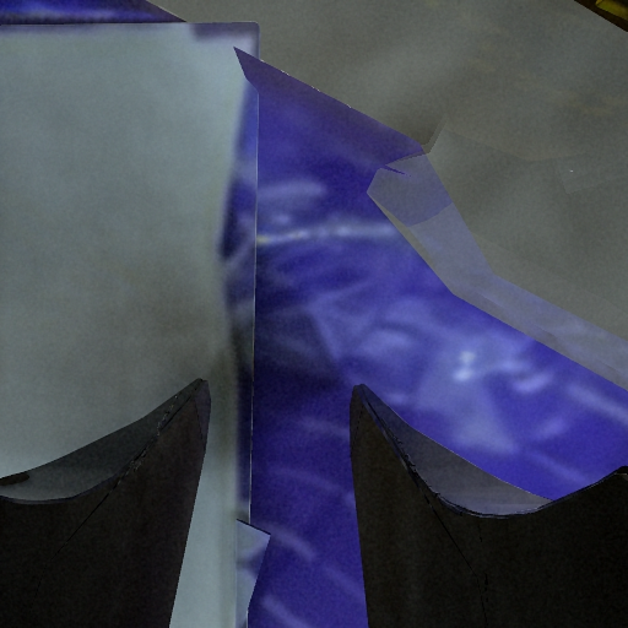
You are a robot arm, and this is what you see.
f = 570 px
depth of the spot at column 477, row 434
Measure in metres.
0.160 metres

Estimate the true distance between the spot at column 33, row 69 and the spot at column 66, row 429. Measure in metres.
0.093 metres

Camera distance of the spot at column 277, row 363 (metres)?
0.160 metres

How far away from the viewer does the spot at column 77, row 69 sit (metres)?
0.142 metres

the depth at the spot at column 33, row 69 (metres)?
0.142 metres

